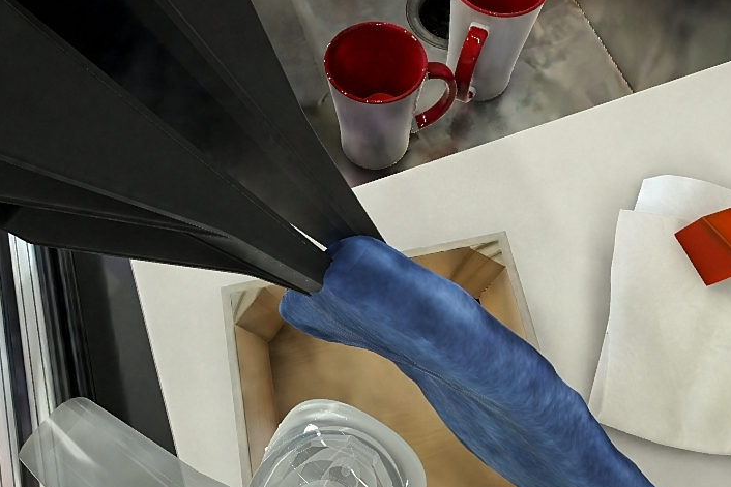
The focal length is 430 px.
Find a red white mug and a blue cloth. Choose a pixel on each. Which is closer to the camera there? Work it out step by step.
Red white mug: at (373, 145), depth ~ 41.7 cm
Blue cloth: at (569, 476), depth ~ 10.4 cm
Compare the depths: 10.4 < 41.7
Closer: blue cloth
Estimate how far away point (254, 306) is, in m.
0.191
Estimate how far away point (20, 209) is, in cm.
8.8
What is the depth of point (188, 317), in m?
0.248
